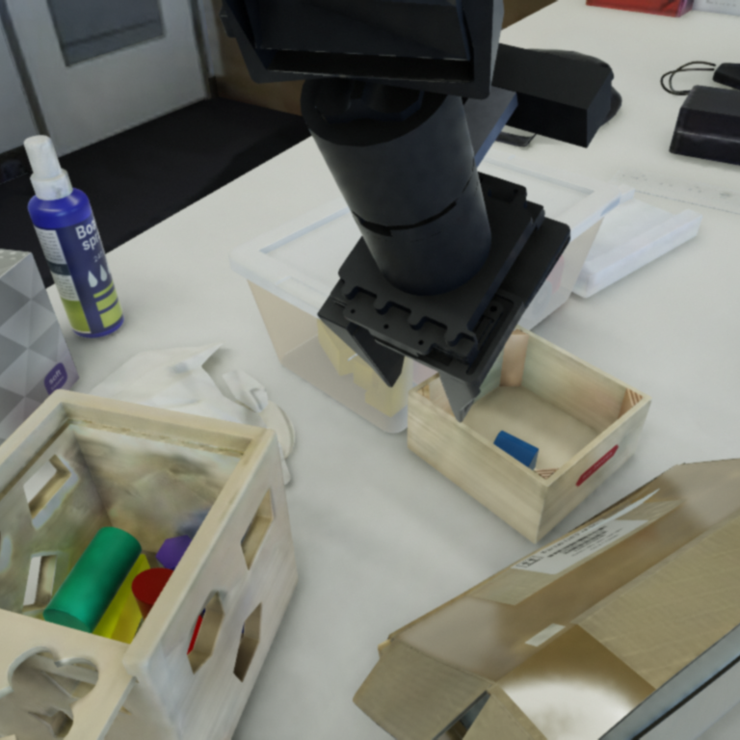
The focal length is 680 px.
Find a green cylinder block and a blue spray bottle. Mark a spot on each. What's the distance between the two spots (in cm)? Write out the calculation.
Green cylinder block: pixel (83, 591), depth ≈ 38.4 cm
Blue spray bottle: pixel (92, 289), depth ≈ 64.4 cm
Gap across the image ≈ 22.7 cm
Depth gap = 64.4 - 38.4 = 26.0 cm
Straight-line distance = sqrt(gap across the image^2 + depth gap^2) = sqrt(22.7^2 + 26.0^2) = 34.5 cm
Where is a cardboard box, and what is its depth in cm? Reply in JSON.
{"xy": [550, 680], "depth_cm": 27.9}
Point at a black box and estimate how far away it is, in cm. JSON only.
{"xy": [718, 136], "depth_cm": 98.3}
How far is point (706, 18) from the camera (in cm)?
166.9
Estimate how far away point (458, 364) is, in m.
0.323
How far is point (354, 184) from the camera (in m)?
0.255
